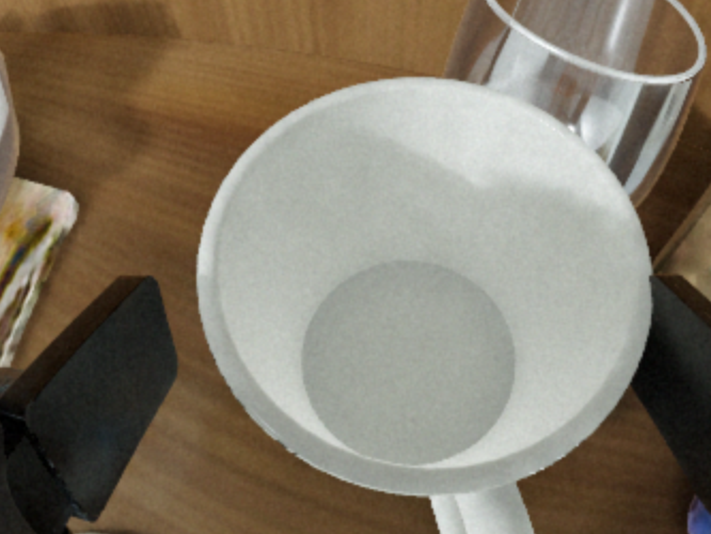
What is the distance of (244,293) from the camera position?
89 millimetres

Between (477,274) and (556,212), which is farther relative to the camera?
(477,274)

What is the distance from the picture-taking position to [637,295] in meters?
0.067

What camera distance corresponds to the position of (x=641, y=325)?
6.4 centimetres

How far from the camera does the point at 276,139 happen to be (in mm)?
85

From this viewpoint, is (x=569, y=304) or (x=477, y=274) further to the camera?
(x=477, y=274)

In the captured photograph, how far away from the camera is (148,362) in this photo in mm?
71

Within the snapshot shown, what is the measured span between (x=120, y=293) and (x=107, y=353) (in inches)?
0.42

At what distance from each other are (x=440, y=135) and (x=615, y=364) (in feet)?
0.211

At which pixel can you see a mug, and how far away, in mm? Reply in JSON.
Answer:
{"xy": [460, 312], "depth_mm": 155}

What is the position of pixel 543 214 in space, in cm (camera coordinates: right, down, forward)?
(4.5, -1.2, 10.2)

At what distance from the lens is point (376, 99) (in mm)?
91

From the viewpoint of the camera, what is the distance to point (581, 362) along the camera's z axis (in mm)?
82

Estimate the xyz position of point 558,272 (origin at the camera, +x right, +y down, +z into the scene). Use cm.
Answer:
(4.9, 0.2, 10.5)

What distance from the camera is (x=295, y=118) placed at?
3.42 inches

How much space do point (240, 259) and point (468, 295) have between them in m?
0.094

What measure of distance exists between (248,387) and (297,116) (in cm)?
5.2

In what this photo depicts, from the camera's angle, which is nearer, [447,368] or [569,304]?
[569,304]
